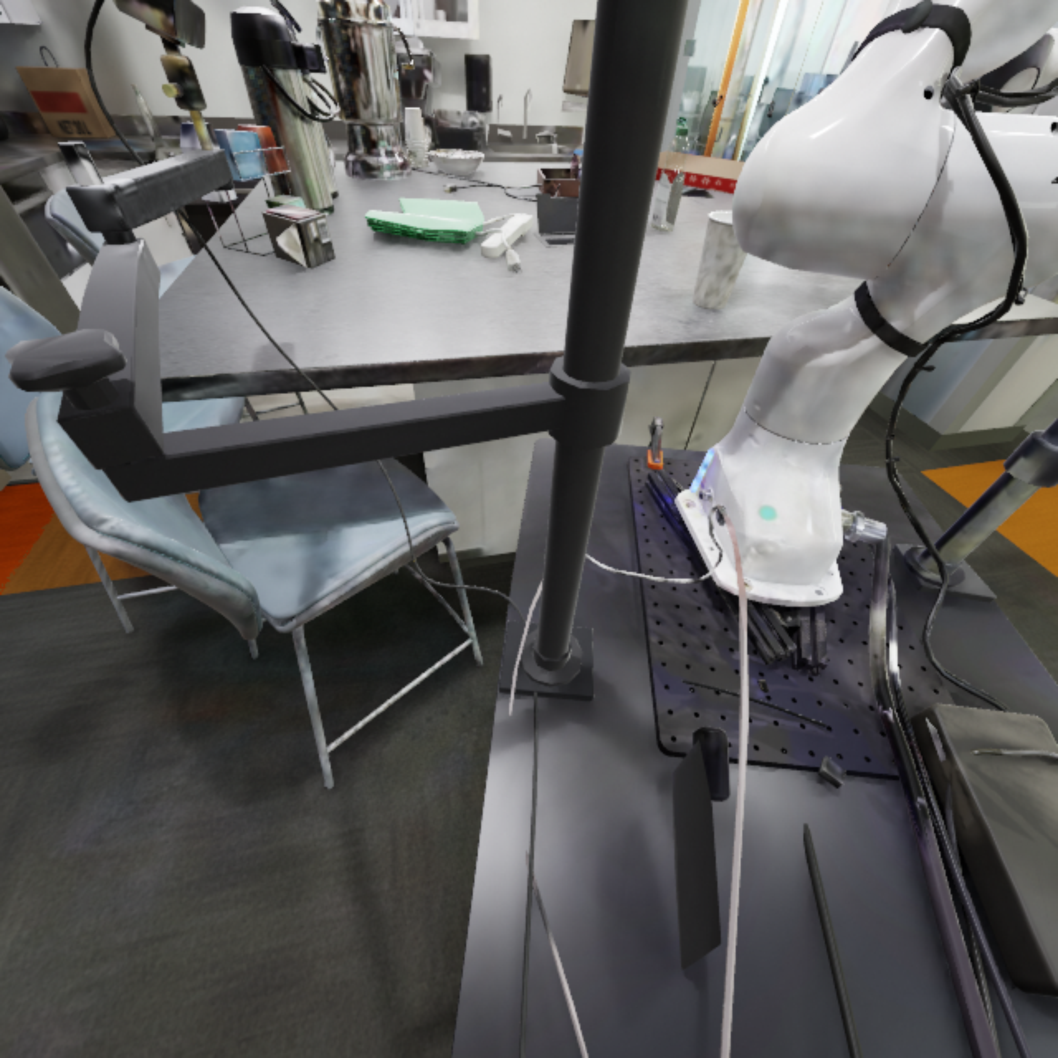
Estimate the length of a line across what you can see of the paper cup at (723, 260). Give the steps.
Real size ~ 7.4 cm
Opposite edges: (701, 257), (742, 264)
Size in pixels = sqrt((742 - 701)**2 + (264 - 257)**2) = 42 px
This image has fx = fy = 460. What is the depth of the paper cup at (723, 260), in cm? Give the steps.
Distance = focal length * real size / size in pixels = 460 * 7.4 / 42 = 81.0 cm
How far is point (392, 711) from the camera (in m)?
1.310
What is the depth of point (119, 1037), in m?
0.868
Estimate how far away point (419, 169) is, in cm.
177.2
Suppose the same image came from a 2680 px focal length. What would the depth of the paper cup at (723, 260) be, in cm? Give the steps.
Distance = focal length * real size / size in pixels = 2680 * 7.4 / 42 = 472.2 cm
